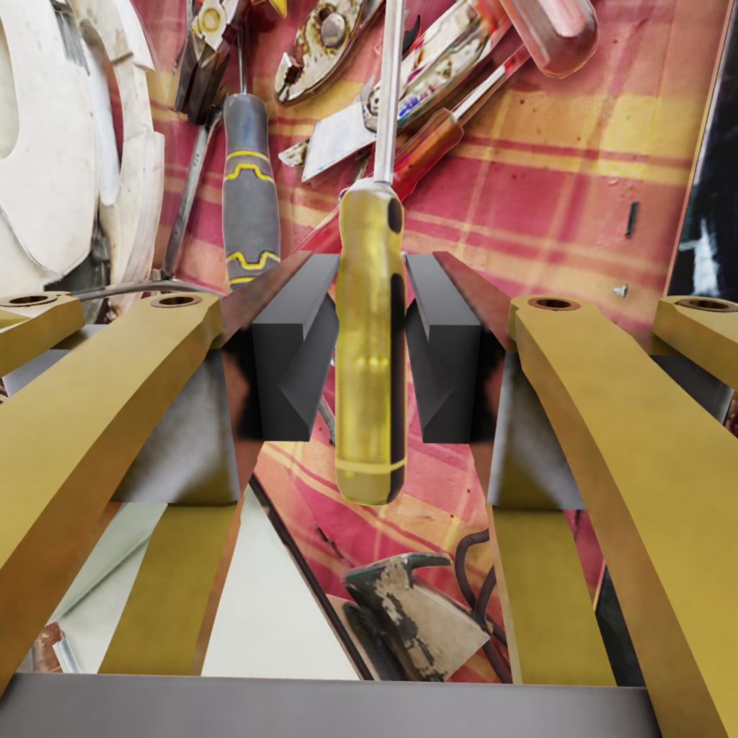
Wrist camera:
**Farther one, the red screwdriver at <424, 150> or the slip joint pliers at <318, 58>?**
slip joint pliers

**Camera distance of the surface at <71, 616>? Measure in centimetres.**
23.4

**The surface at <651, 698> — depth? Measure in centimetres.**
1.7

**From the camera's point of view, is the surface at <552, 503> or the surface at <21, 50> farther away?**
surface at <21, 50>

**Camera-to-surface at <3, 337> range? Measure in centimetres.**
4.4

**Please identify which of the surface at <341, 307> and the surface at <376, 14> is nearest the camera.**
surface at <341, 307>

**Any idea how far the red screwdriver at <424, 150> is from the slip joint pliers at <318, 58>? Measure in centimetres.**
9.1

